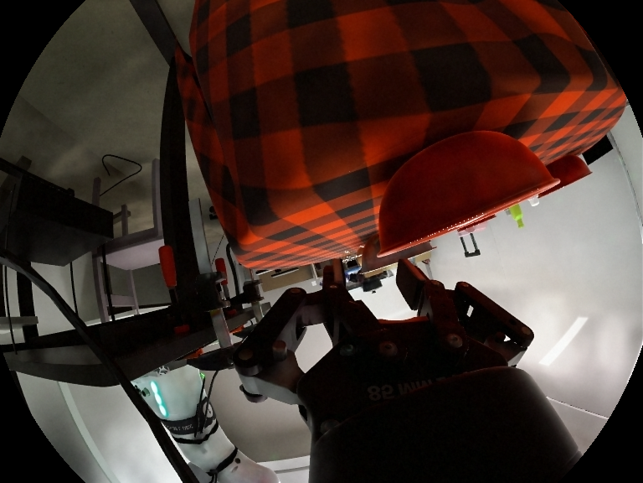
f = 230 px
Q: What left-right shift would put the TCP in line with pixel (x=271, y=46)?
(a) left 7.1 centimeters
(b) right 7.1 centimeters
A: (a) left 7.1 centimeters
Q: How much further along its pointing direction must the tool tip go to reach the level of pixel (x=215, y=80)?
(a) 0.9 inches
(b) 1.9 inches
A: (b) 1.9 inches
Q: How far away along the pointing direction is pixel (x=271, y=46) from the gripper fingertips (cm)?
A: 0.5 centimeters.
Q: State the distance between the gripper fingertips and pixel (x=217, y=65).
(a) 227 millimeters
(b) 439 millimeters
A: (a) 227 millimeters
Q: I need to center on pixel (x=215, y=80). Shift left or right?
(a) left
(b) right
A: (a) left
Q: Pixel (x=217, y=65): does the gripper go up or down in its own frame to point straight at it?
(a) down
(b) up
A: (b) up
